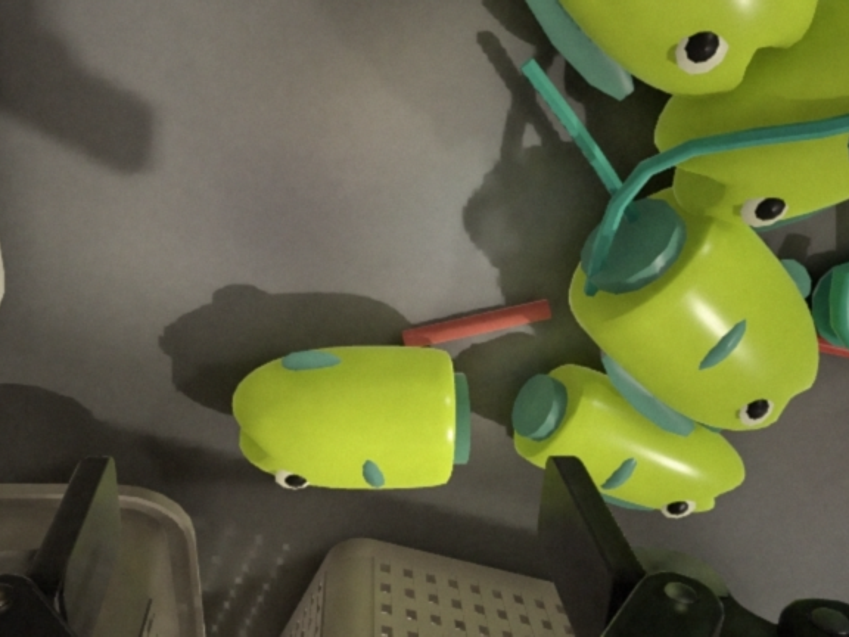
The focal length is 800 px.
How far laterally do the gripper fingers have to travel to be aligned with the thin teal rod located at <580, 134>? Right: 6.3cm.
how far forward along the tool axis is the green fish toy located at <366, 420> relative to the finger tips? 4.7cm.
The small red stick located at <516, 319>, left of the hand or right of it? Right.
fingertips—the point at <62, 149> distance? 11.1cm.
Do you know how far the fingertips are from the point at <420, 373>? 6.0cm.
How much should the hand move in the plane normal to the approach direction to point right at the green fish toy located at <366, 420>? Right: 1.2cm, down: 1.7cm.
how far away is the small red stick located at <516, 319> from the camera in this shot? 24.2cm.
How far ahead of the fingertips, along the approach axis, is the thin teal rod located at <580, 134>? 5.1cm.
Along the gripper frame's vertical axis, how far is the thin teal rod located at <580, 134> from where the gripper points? Up: 6.1cm.
